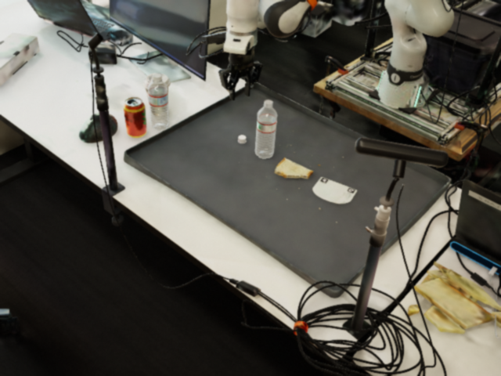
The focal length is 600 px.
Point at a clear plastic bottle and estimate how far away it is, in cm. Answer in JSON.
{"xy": [163, 124], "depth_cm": 195.5}
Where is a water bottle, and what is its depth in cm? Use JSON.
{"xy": [268, 142], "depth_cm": 183.6}
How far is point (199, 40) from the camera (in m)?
1.97
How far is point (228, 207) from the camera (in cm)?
170.2
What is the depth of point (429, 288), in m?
1.45
